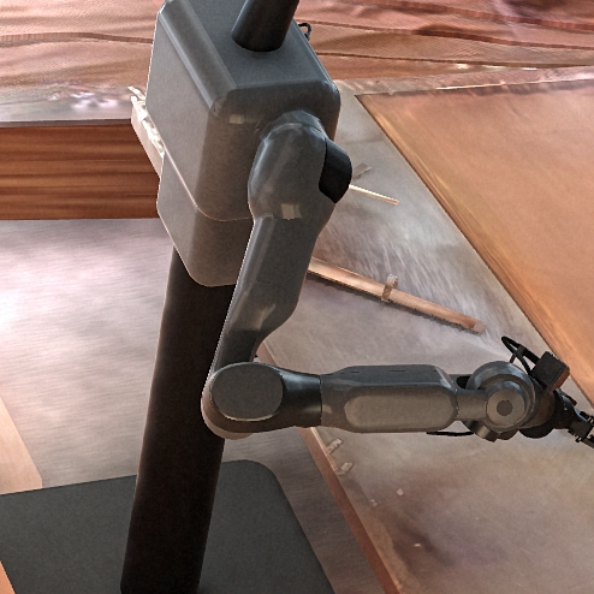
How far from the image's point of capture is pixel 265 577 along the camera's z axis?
4639mm

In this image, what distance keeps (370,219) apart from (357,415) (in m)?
1.022

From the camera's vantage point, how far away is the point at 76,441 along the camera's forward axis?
5.222m

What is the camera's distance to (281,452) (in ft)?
17.341

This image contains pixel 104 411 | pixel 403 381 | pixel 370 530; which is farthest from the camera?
pixel 104 411

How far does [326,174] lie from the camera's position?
374.6cm

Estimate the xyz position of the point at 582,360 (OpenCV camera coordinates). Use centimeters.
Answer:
(46.3, 10.2, 442.9)

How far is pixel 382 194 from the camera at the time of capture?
469.8 cm

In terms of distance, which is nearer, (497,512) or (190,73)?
(190,73)

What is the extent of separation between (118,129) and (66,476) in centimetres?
83.5

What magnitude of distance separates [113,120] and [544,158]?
106.6 cm

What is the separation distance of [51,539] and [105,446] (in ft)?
1.983

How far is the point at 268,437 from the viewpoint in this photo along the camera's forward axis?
5.314 meters

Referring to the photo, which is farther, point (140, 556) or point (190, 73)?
point (140, 556)

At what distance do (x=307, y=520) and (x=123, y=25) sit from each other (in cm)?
124.2

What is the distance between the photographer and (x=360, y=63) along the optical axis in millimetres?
5846

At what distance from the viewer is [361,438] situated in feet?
13.791

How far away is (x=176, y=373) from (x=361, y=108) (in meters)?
0.882

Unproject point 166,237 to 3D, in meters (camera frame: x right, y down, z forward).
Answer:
(-0.274, -0.125, 5.749)

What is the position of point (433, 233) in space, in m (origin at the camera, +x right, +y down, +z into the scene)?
(0.231, -0.107, 4.632)

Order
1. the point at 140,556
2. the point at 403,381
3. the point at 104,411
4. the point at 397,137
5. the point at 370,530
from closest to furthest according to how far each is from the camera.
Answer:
the point at 403,381, the point at 370,530, the point at 140,556, the point at 397,137, the point at 104,411

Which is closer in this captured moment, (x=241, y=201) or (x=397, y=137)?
(x=241, y=201)

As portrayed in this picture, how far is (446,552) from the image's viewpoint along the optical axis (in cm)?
403.6
